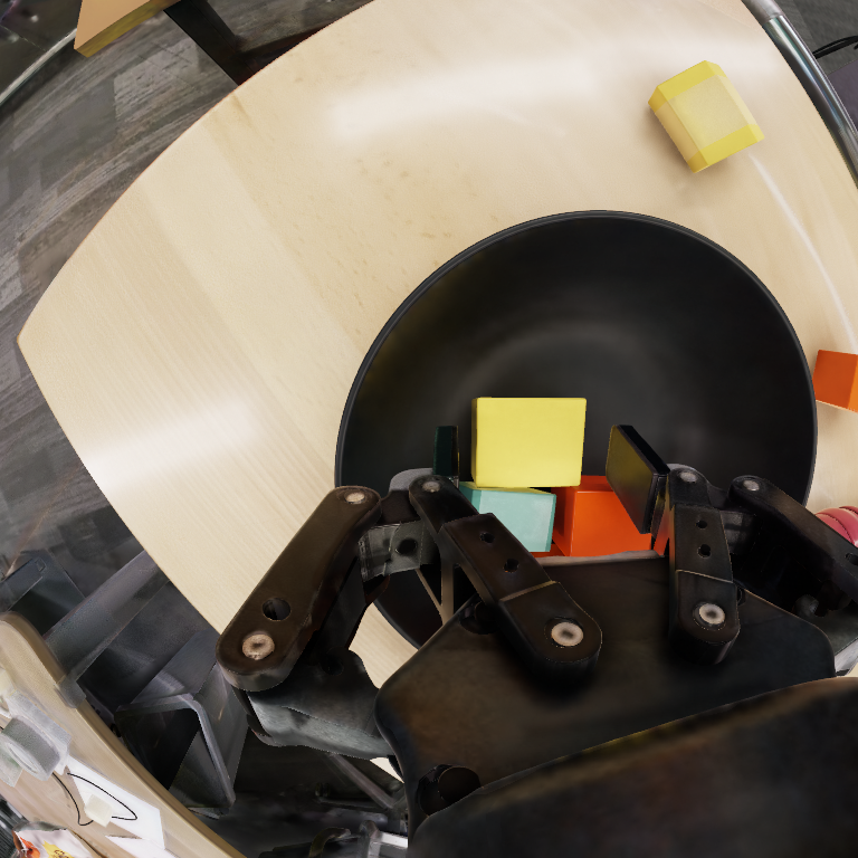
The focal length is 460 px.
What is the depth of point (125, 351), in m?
0.176
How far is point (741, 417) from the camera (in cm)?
17.2
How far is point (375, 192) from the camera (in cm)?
17.0
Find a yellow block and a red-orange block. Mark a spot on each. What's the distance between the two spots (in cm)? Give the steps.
Yellow block: pixel (502, 436), depth ≈ 16.0 cm
Red-orange block: pixel (850, 392), depth ≈ 17.3 cm
Difference across the image ≈ 17.5 cm
Depth difference = 17.3 − 16.0 = 1.3 cm
Distance = √(difference across the image² + depth difference²) = √(17.5² + 1.3²) = 17.5 cm
